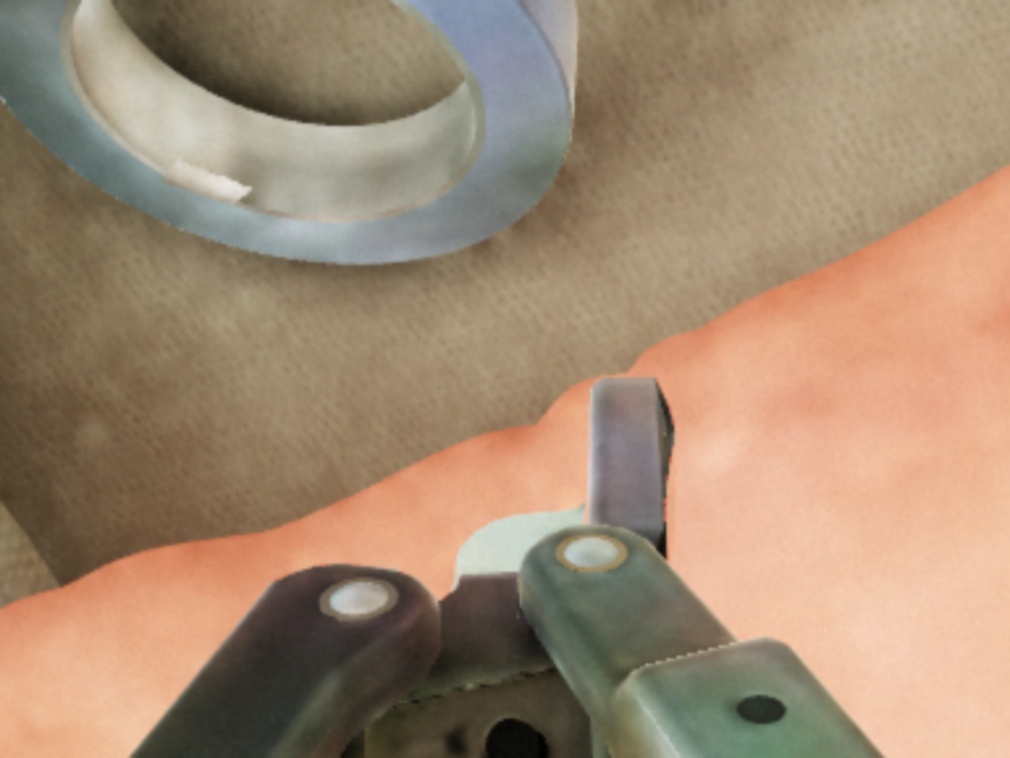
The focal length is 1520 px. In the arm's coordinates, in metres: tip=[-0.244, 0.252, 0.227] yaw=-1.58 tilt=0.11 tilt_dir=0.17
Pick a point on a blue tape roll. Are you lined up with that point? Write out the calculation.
Blue tape roll: pixel (184, 132)
Where the gripper would land: (737, 163)
Gap right in the image ≈ -0.114 m
Gap up in the image ≈ 0.014 m
Image right, in the arm's axes = (cos(yaw), sin(yaw)) = (cos(-1.58), sin(-1.58)) = (-0.009, -1.000)
Image up, in the arm's axes = (-sin(yaw), cos(yaw)) = (1.000, -0.009)
Move = gap right × image right + gap up × image up = -0.114 × (-0.009, -1.000) + 0.014 × (1.000, -0.009) = (0.015, 0.114) m
Goal = tip + move = (-0.244, 0.252) + (0.015, 0.114) = (-0.229, 0.366) m
Length of the move = √(0.015² + 0.114²) = 0.115 m
Lined up (within 0.02 m)? 0.115 ≥ 0.02, so no
